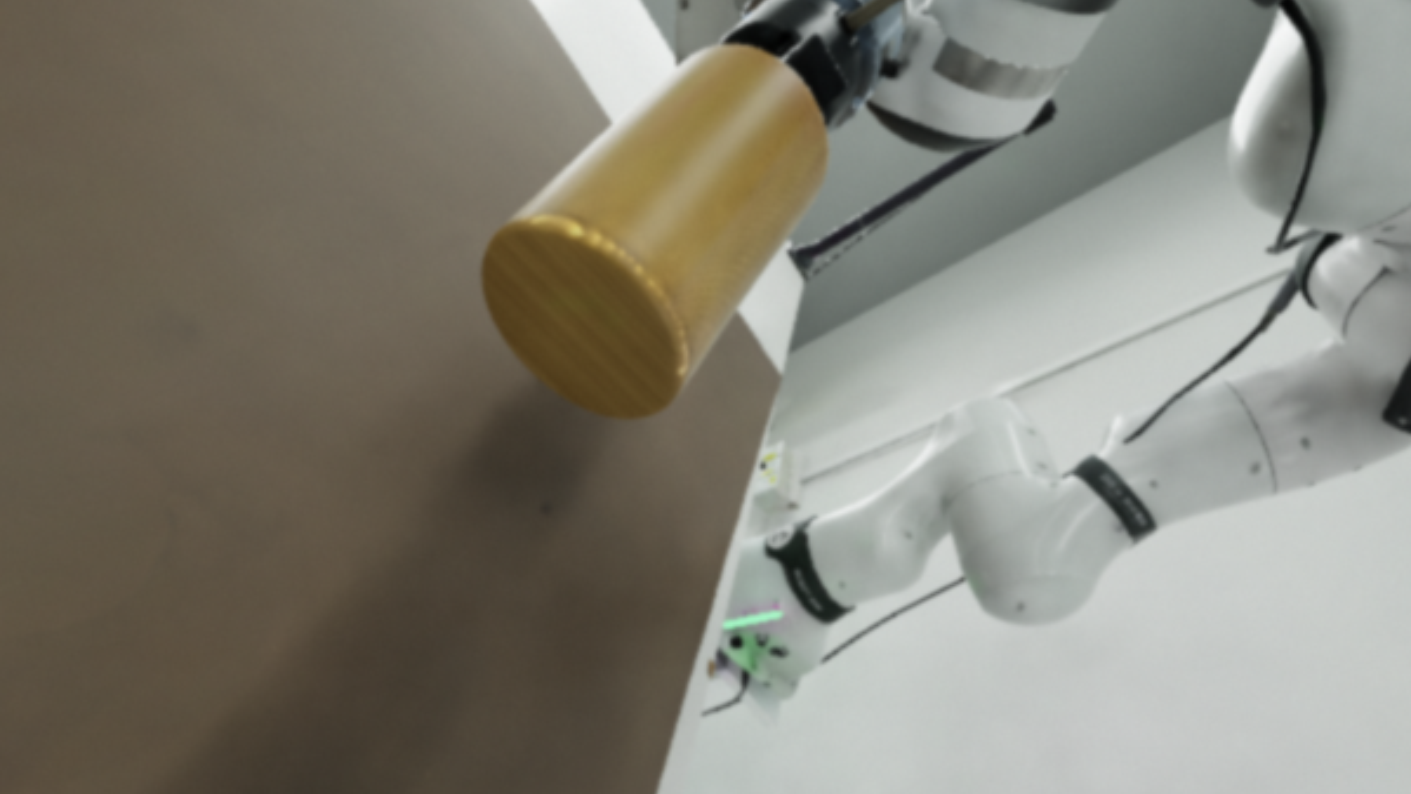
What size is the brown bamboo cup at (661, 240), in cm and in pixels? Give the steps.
Real size ≈ 15.0 cm
Edges: (530, 371), (810, 92)
Size in the image = √((810 - 530)² + (371 - 92)²) = 395 px
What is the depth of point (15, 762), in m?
0.254
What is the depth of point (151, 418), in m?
0.335
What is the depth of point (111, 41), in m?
0.395
